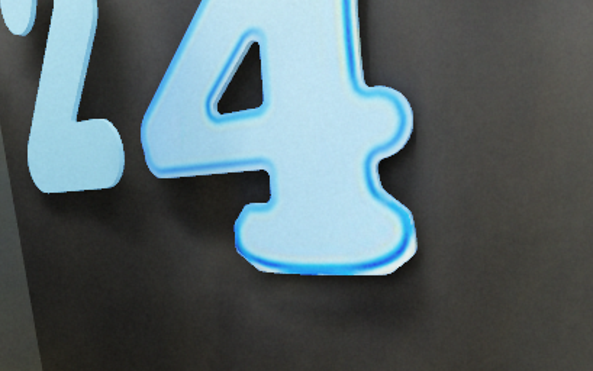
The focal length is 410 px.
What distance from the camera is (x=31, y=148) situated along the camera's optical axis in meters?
0.46

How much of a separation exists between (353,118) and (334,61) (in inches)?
1.66

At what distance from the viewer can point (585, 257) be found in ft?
0.86

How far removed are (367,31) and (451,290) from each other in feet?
0.62

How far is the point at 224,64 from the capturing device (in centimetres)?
34.0

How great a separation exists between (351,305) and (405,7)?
212 mm

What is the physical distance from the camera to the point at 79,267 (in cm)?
45.1

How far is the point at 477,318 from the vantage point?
268 mm

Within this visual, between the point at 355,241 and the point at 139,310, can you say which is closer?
the point at 355,241

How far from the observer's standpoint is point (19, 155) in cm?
49.2

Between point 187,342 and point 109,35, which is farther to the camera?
point 109,35

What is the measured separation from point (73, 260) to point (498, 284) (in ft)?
1.39

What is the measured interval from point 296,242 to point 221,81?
5.75 inches

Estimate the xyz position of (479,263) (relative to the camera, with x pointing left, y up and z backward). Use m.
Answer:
(-0.121, -0.052, -0.263)

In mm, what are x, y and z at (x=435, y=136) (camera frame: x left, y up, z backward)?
(-89, 31, -259)

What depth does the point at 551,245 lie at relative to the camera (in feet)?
0.87

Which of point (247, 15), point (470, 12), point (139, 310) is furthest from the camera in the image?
point (139, 310)

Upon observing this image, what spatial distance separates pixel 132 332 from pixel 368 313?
0.26 meters

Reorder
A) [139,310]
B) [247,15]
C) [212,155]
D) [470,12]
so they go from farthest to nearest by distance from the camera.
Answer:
[139,310], [212,155], [247,15], [470,12]

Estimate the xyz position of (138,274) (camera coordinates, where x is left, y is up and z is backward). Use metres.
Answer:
(0.160, -0.092, -0.423)

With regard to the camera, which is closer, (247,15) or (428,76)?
(428,76)

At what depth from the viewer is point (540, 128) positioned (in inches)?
10.40

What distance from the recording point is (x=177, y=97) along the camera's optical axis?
0.37 metres
